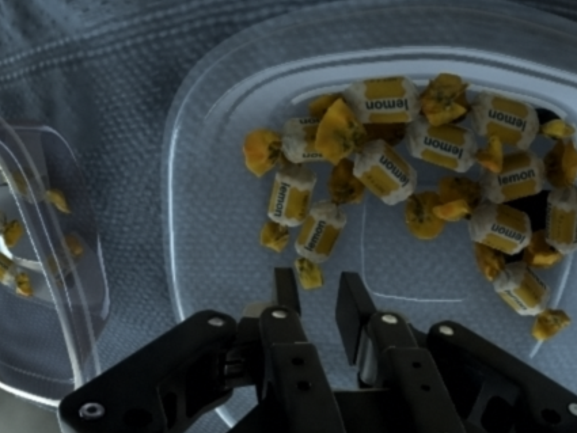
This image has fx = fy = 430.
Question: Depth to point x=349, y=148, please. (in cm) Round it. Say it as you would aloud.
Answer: fourteen centimetres

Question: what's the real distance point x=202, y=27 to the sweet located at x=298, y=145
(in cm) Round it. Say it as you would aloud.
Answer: six centimetres

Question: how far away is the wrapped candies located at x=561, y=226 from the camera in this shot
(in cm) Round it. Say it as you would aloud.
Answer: thirteen centimetres

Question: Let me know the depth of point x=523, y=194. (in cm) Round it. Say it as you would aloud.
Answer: fourteen centimetres

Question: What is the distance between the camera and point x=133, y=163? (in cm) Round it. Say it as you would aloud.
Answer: eighteen centimetres

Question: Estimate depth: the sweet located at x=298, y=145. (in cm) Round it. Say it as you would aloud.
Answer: fourteen centimetres

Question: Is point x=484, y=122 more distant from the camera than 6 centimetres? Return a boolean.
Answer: true

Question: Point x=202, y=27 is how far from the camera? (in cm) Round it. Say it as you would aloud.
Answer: sixteen centimetres

